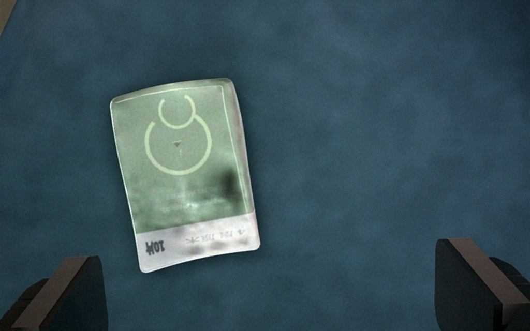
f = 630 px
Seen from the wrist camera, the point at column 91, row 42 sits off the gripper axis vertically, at 5.0 centimeters up.
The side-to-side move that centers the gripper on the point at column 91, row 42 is 7.7 centimeters to the left.
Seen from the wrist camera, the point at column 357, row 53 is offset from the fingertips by 4.2 centimeters to the right.
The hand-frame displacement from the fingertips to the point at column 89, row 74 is 7.8 centimeters to the left, 3.6 centimeters up and 14.2 centimeters forward.
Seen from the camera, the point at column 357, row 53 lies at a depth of 28.7 centimeters.
